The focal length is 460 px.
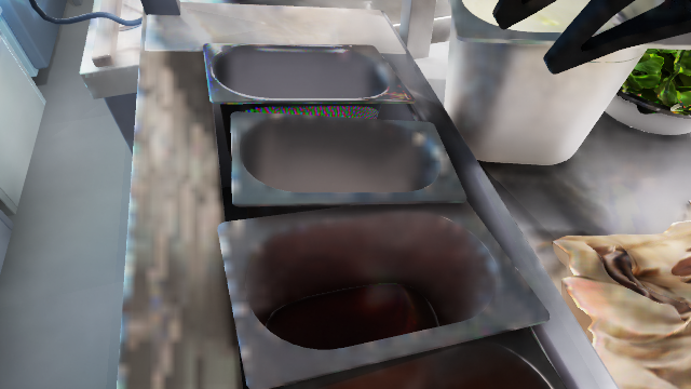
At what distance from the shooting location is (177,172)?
0.311 m

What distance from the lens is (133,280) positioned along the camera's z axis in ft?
0.825

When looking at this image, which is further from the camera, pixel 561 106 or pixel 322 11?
pixel 322 11

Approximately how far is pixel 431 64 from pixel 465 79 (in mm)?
179

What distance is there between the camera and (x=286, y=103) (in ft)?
1.194

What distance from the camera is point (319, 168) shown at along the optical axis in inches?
15.50

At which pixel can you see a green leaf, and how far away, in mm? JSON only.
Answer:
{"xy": [649, 79], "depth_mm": 439}

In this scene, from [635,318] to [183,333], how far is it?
10.70 inches

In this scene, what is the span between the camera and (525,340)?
0.851ft

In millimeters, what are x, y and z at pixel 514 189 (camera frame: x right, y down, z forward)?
(154, -4, 419)

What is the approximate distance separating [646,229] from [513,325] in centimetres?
20.9

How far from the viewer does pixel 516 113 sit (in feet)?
1.250

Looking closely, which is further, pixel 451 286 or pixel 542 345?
pixel 451 286

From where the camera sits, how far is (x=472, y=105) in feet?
1.283

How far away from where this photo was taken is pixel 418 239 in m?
0.331

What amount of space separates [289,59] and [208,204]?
0.650ft

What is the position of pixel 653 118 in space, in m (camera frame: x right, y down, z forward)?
(0.292, -0.072, 0.436)

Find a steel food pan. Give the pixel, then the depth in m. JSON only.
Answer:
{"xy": [373, 162], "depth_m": 0.398}

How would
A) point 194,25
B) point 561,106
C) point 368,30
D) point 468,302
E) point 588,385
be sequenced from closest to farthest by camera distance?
point 588,385, point 468,302, point 561,106, point 194,25, point 368,30
